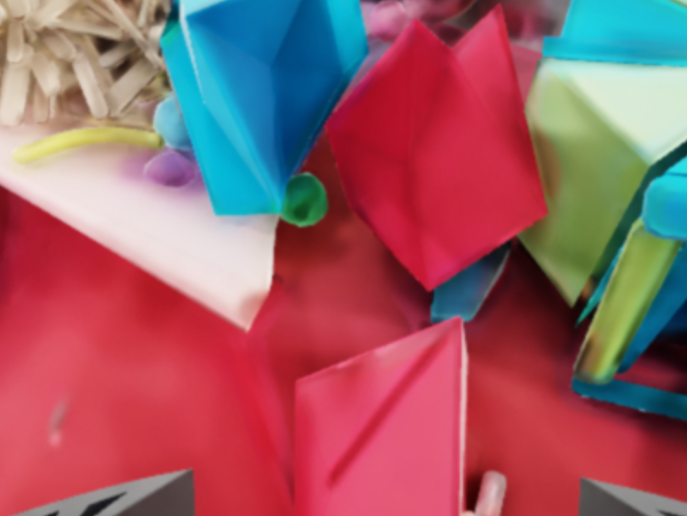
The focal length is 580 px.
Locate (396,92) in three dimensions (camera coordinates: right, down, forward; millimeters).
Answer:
(18, -56, 201)

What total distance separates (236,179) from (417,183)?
7.1 centimetres

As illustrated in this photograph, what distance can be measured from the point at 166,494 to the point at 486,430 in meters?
0.14

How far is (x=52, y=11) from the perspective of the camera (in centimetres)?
27.4

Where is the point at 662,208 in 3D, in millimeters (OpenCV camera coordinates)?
(78, -11, 141)

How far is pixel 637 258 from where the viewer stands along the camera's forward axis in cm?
16.2

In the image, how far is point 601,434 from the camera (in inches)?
8.10

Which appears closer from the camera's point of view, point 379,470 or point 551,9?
point 379,470

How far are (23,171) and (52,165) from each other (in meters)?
0.01

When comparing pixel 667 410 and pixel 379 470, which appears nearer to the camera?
pixel 379 470

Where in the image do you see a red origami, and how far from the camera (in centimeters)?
(474, 181), 20.4 centimeters

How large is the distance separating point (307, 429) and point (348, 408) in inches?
0.74

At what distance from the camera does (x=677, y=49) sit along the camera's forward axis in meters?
0.19

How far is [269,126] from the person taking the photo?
9.29 inches

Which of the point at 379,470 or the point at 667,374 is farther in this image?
the point at 667,374

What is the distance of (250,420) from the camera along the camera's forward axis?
8.45 inches

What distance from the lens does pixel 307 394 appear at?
0.19m

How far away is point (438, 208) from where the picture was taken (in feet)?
0.69
